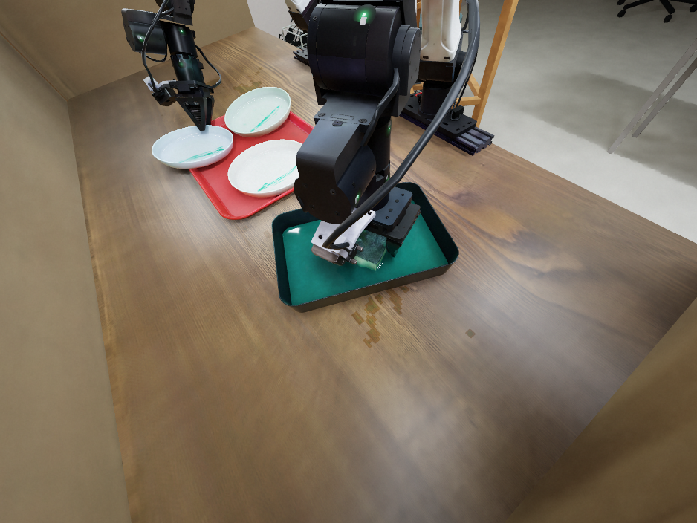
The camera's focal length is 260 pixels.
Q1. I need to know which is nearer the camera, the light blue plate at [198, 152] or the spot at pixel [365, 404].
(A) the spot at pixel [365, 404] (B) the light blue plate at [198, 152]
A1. A

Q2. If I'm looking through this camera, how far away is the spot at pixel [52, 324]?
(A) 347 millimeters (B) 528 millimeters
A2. A

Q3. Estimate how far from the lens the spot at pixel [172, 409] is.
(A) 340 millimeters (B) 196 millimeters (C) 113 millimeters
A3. A

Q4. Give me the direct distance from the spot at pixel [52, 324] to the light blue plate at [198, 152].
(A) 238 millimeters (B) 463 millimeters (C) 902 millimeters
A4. B

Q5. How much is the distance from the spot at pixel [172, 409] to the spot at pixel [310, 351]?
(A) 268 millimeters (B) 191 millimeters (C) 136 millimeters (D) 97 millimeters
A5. B

